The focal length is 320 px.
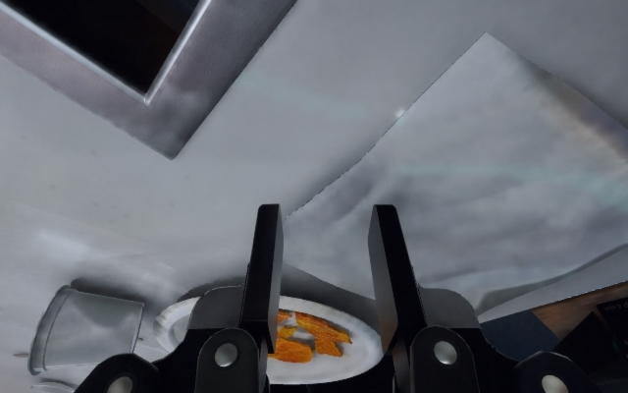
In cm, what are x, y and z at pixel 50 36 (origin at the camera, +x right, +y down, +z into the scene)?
(-7.6, -4.6, 9.1)

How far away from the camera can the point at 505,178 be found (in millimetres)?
112

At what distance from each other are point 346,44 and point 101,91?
79 mm

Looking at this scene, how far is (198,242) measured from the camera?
15.8 centimetres

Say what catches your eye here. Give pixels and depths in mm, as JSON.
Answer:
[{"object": "clear plastic cup", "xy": [98, 331], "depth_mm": 177}, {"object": "orange chip", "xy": [298, 351], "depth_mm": 239}]

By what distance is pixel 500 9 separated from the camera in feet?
0.263

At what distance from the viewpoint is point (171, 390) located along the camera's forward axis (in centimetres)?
6.3

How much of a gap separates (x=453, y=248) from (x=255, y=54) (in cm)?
11.3

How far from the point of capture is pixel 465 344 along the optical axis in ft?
0.209

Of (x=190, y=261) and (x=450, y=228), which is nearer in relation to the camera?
(x=450, y=228)

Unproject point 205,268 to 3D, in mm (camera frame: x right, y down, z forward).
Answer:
(-60, 40, 175)

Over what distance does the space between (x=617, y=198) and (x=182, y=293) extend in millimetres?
218

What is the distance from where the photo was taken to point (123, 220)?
0.490 ft

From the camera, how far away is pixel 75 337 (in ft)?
0.562

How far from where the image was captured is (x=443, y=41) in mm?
86

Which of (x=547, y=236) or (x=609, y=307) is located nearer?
(x=547, y=236)

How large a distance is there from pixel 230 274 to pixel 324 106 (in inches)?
4.60

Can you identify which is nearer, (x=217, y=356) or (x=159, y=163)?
(x=217, y=356)
